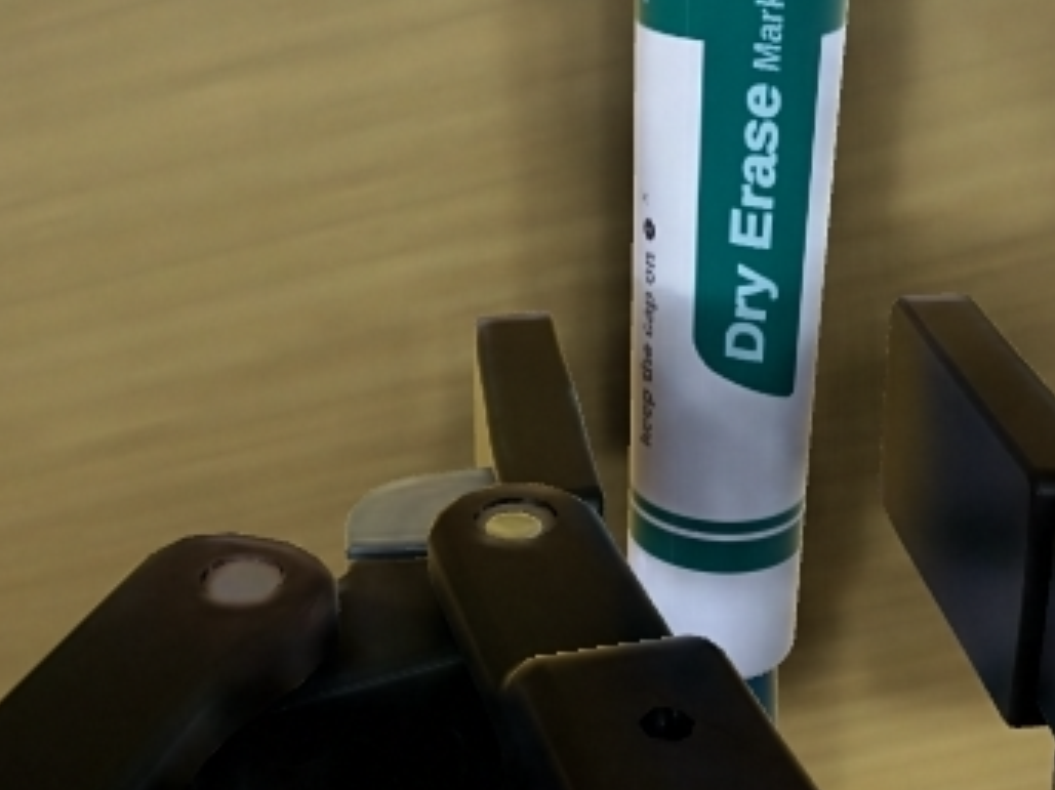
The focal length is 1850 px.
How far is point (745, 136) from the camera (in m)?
0.157
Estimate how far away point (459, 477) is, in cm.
14.4
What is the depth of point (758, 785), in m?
0.091
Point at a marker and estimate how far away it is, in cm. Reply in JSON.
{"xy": [752, 53], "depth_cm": 15.4}
